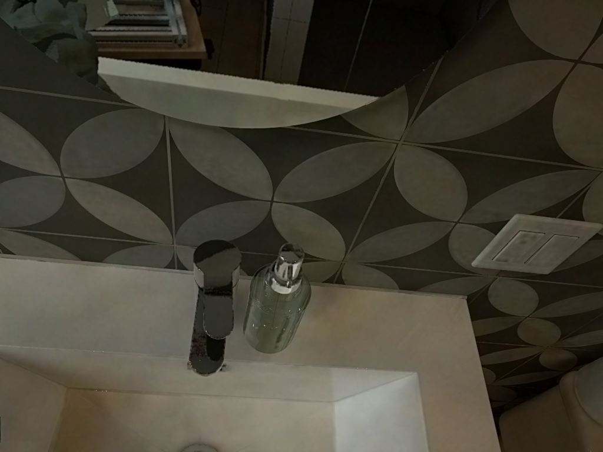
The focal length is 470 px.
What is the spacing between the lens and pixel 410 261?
2.075 ft

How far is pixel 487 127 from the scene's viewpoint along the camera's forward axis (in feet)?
1.447

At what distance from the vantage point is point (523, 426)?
3.285ft

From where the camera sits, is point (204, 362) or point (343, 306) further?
point (343, 306)

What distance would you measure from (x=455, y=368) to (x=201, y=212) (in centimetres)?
39.9

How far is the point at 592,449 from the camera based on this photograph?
81.6cm

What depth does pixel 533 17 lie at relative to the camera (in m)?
0.353

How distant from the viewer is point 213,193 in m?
0.519

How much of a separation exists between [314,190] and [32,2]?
298 millimetres

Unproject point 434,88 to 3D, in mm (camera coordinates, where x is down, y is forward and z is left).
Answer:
(-118, 406, -115)

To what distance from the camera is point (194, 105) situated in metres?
0.406

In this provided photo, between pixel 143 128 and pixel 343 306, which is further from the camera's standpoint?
pixel 343 306

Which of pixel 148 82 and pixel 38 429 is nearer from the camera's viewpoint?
pixel 148 82

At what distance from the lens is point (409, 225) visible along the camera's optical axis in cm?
56.6

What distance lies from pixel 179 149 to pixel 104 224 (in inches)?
6.74

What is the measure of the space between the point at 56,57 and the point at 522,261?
57.2 cm

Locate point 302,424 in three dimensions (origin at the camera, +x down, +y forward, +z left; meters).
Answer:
(0.288, 0.684, -0.002)
